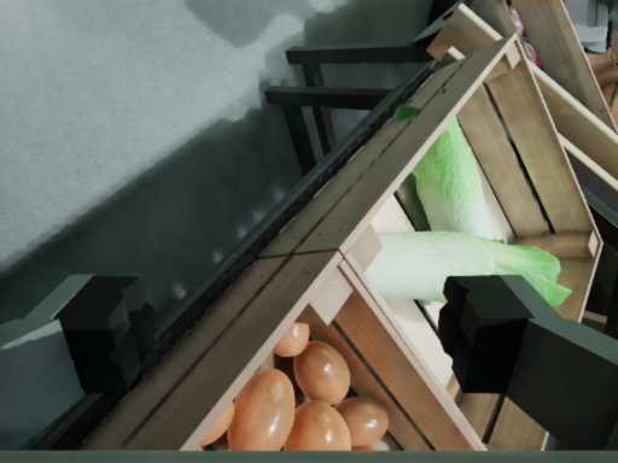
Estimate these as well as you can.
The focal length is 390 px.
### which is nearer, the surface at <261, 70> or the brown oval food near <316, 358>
The brown oval food near <316, 358>, it seems.

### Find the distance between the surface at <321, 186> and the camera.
Approximately 449 mm.

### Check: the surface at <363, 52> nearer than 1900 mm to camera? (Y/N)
Y.

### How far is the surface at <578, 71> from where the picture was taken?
625 mm, roughly.

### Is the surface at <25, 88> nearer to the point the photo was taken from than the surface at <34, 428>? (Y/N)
N.

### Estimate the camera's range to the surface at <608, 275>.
Somewhere near 1091 mm.

